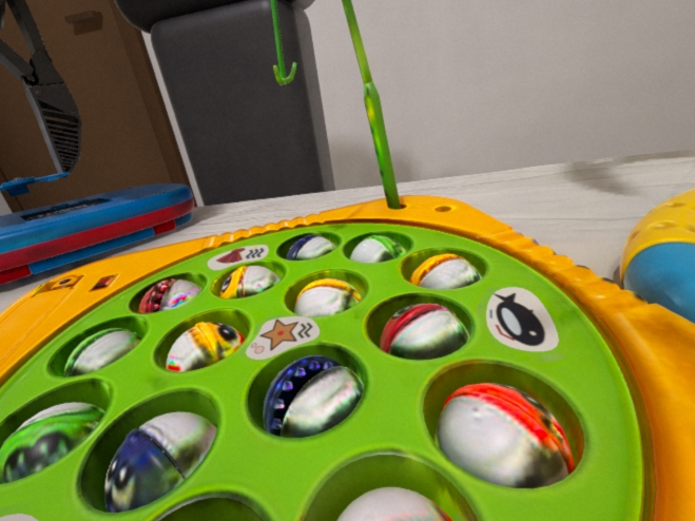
So how far away from us is the green fishing rod at pixel (364, 69) in this picture? 120 millimeters
What distance is there between the green fishing rod at pixel (364, 69) and the toy fish at pixel (317, 393)? 106 millimeters
Depth of pixel (433, 58) minus depth of the blue battery cover at pixel (18, 184)? 937 millimeters
Does pixel (312, 509) lie farther from the camera than pixel (379, 81)? True or false? False
How far away from the viewer does pixel (328, 58) sit? 1178 millimeters
Please report the distance between the lens and the toy fish at pixel (317, 393). 64 millimeters
